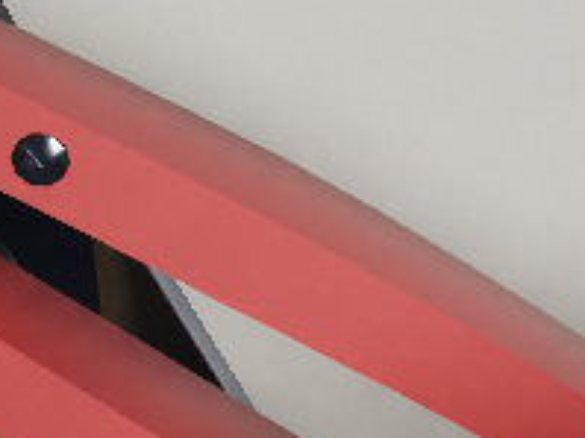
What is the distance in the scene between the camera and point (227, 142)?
0.396ft

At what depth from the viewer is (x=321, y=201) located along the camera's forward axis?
12.1 centimetres

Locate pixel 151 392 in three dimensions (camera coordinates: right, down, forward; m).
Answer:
(-0.008, 0.009, 0.123)

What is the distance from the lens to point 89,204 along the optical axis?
4.52 inches

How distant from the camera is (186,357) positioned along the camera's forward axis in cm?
56.3

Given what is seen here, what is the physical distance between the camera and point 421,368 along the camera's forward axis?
119 mm

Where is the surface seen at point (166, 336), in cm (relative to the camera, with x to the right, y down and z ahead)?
(-3.2, 3.0, 57.4)

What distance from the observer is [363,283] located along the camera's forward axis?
0.384 feet

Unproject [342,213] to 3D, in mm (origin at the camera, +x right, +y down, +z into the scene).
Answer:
(3, 0, 121)

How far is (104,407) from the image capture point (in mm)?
119

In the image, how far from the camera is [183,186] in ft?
0.38

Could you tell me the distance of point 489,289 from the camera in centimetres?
12.5
